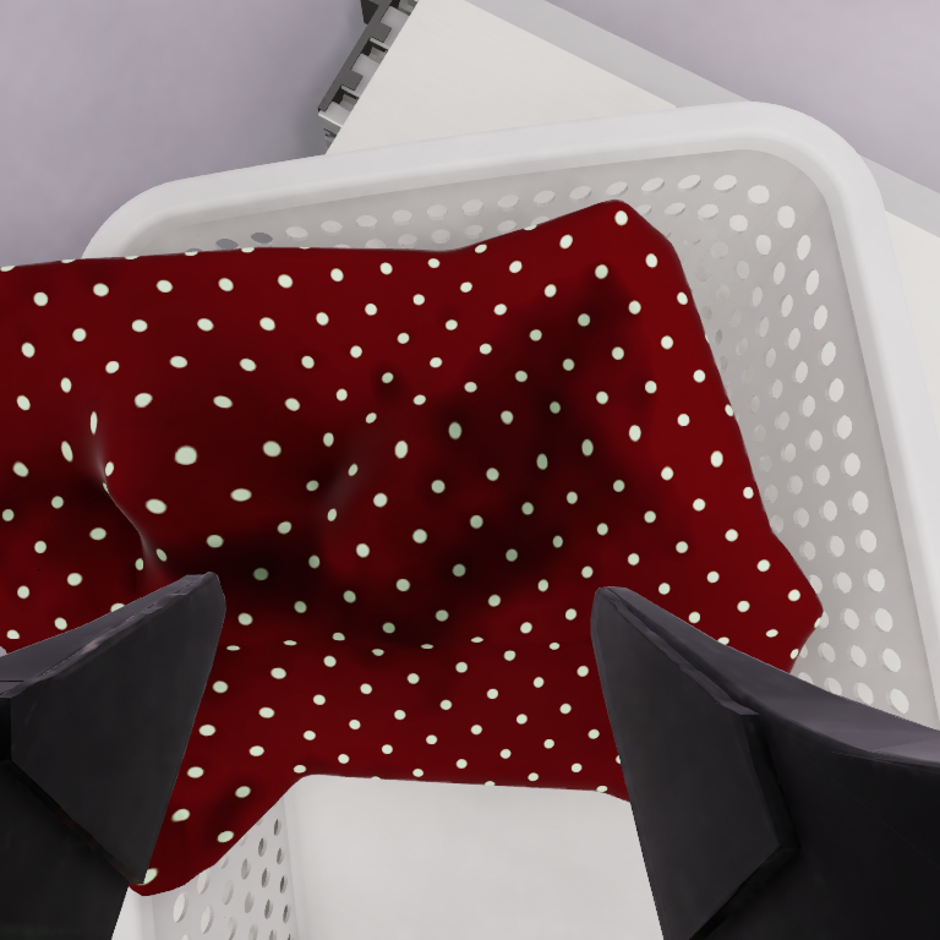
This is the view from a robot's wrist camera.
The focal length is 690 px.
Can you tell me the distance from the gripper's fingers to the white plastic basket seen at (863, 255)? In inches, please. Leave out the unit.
7.3
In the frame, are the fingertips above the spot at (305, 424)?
no
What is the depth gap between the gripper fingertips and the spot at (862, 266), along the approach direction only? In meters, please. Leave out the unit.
0.119
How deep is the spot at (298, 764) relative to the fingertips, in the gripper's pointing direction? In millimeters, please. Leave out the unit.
9
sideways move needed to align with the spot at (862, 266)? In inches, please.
right by 5.5
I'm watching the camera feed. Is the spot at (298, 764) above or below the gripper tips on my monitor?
below
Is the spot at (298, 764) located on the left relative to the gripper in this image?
yes
